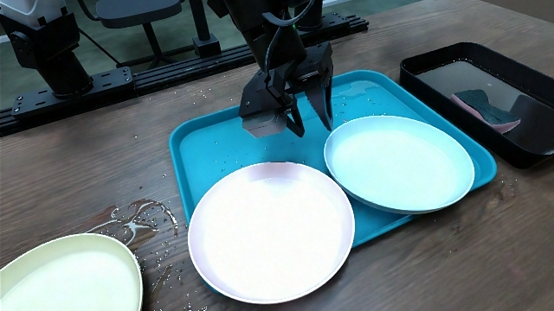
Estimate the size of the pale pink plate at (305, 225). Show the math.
Actual size ≈ 18.3 cm
Edges: (188, 232), (354, 232)
Size in pixels = 354 - 188 = 166 px
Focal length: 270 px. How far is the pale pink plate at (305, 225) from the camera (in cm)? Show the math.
Distance from the camera = focal length × actual size / size in pixels = 270 × 18.3 / 166 = 29.8 cm
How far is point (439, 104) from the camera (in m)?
0.45
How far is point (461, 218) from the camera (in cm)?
33.4
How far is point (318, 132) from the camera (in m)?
0.45
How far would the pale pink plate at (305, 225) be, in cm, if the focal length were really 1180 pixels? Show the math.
Distance from the camera = focal length × actual size / size in pixels = 1180 × 18.3 / 166 = 130.1 cm
